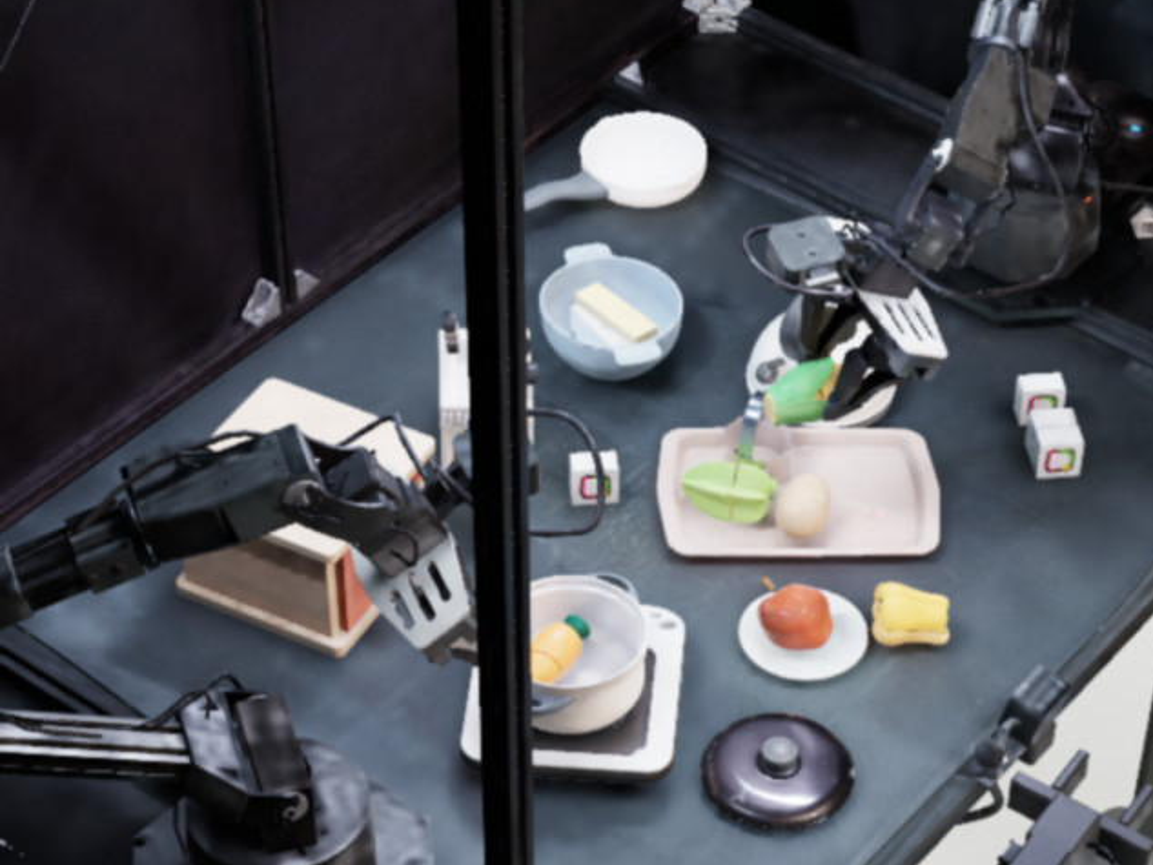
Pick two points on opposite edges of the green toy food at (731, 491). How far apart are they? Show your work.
Real size ≈ 7.5 cm
Opposite edges: (683, 488), (773, 495)
Size in pixels = √((773 − 683)² + (495 − 488)²) = 90 px
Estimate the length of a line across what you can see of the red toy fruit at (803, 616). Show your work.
Real size ≈ 5.4 cm
Opposite edges: (761, 627), (830, 610)
Size in pixels = √((830 − 761)² + (627 − 610)²) = 71 px
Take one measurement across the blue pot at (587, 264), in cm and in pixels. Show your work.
Real size ≈ 12.3 cm
Opposite edges: (544, 283), (672, 346)
Size in pixels = √((672 − 544)² + (346 − 283)²) = 143 px
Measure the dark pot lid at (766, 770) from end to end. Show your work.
Real size ≈ 11.3 cm
Opposite edges: (701, 761), (854, 783)
Size in pixels = √((854 − 701)² + (783 − 761)²) = 155 px
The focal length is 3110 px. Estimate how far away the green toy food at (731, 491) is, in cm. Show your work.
Depth = focal length × real size ÷ size in pixels = 3110 × 7.5 ÷ 90 = 259.2 cm
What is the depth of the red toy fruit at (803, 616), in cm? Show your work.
Depth = focal length × real size ÷ size in pixels = 3110 × 5.4 ÷ 71 = 236.5 cm
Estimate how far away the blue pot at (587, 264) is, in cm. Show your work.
Depth = focal length × real size ÷ size in pixels = 3110 × 12.3 ÷ 143 = 267.5 cm
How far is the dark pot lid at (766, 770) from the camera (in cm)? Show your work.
Depth = focal length × real size ÷ size in pixels = 3110 × 11.3 ÷ 155 = 226.7 cm
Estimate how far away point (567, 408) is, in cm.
255.6
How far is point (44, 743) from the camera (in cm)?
197.7
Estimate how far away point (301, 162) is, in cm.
255.2
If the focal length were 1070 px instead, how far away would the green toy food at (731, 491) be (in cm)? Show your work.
Depth = focal length × real size ÷ size in pixels = 1070 × 7.5 ÷ 90 = 89.2 cm
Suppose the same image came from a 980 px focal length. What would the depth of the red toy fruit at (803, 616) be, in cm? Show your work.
Depth = focal length × real size ÷ size in pixels = 980 × 5.4 ÷ 71 = 74.5 cm
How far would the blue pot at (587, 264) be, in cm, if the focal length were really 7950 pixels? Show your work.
Depth = focal length × real size ÷ size in pixels = 7950 × 12.3 ÷ 143 = 683.8 cm
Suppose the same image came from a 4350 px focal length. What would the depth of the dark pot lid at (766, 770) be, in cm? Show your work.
Depth = focal length × real size ÷ size in pixels = 4350 × 11.3 ÷ 155 = 317.1 cm
